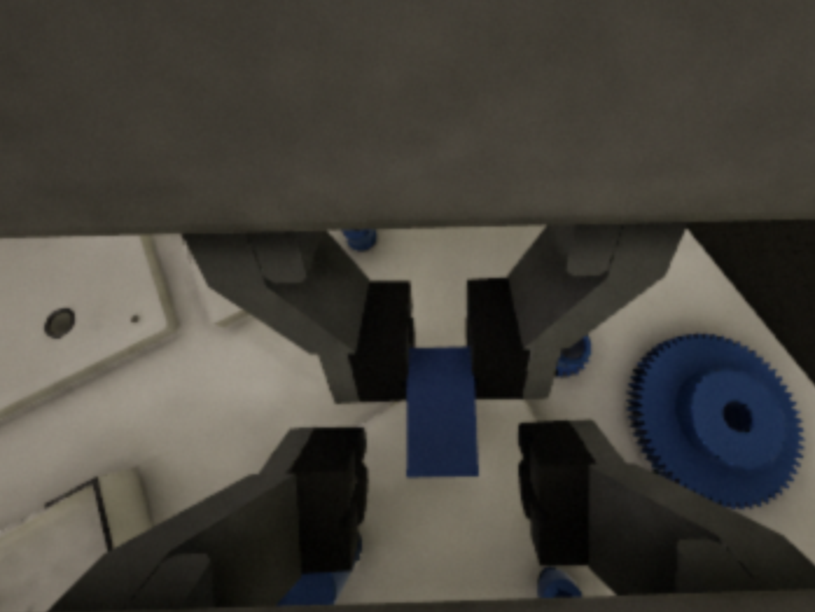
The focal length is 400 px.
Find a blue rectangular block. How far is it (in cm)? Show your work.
Pixel: (444, 381)
Edges: (406, 412), (476, 412)
Size in pixels = 476 − 406 = 70 px
True size ≈ 1.2 cm
Depth = focal length × true size / size in pixels = 400 × 1.2 / 70 = 6.9 cm
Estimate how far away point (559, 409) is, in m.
0.165
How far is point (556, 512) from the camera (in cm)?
6.7
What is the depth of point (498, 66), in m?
0.030
